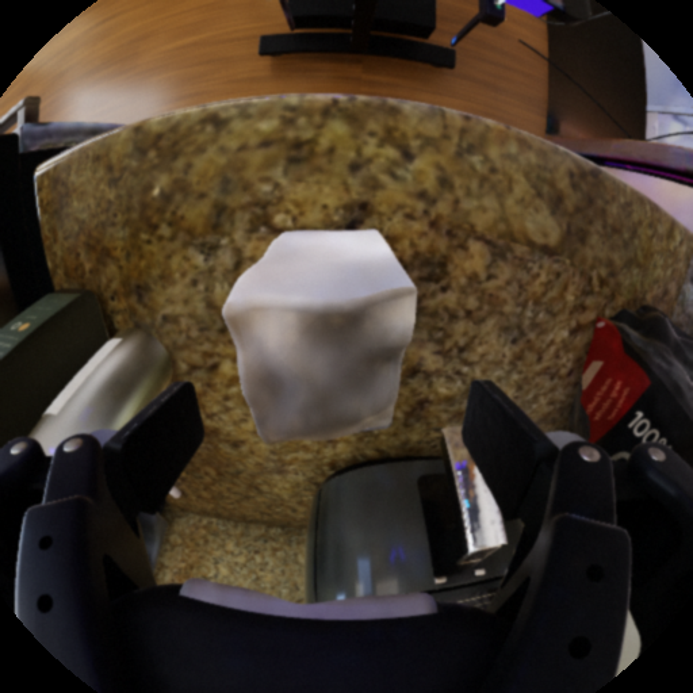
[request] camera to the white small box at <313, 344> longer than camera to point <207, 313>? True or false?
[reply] False
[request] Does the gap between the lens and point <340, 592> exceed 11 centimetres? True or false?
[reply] True
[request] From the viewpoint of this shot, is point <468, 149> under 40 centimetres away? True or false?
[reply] True
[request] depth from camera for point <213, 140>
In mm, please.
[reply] 155 millimetres
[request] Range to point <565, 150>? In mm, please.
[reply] 154 millimetres
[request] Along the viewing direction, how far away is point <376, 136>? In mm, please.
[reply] 160 millimetres
